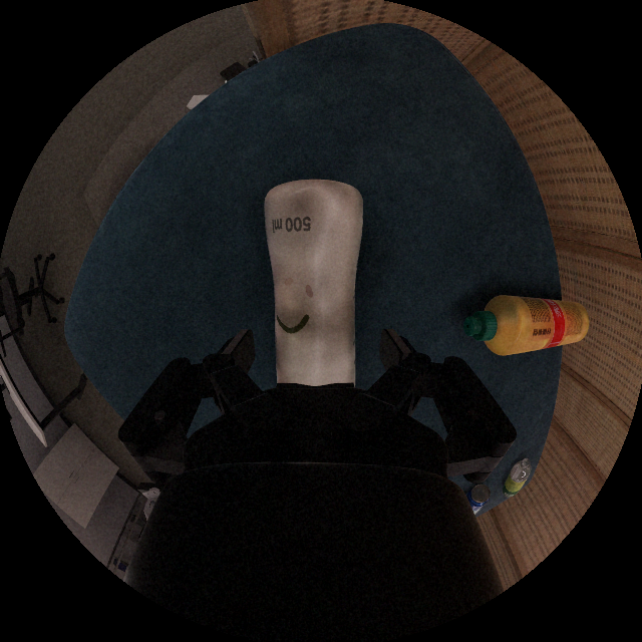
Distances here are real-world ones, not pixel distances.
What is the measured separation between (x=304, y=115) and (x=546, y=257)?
1.024 feet

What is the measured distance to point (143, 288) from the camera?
18.6 centimetres

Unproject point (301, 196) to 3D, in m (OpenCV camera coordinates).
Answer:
(-0.010, -0.066, 0.106)

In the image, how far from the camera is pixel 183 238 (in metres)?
0.17

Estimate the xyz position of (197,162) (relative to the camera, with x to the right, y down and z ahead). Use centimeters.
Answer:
(-11.1, -14.2, 14.5)

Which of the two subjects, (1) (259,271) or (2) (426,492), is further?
(1) (259,271)

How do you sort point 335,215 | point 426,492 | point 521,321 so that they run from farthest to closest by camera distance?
point 521,321 > point 335,215 > point 426,492

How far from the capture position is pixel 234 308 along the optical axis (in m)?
0.20

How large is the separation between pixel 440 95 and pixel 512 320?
22.7cm

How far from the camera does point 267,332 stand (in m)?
0.20

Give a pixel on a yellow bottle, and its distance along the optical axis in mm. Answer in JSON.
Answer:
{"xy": [530, 320], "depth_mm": 144}

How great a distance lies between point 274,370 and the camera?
0.22m

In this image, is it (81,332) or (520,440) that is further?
(520,440)

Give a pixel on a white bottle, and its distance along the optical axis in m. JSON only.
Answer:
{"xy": [304, 225], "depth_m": 0.112}

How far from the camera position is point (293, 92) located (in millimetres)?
123

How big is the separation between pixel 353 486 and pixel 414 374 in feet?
0.21

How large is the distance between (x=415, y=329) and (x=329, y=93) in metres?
0.24

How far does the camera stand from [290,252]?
0.396 feet

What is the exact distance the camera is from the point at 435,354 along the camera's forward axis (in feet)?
0.71
